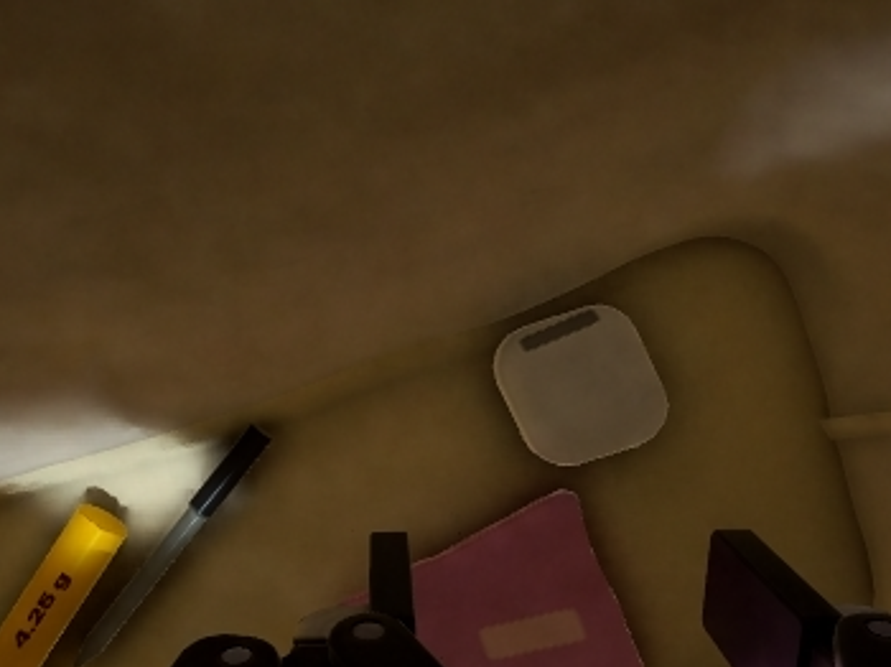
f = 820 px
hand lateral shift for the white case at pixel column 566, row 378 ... right by 0.014m
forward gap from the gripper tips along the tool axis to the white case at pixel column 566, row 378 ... 0.060m
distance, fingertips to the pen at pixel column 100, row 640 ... 0.143m
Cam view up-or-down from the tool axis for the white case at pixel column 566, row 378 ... up
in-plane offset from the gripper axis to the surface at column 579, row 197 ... right by 0.008m, up by 0.071m
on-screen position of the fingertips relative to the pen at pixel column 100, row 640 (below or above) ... above
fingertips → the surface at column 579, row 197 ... 0.079m
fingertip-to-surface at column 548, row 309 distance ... 0.093m
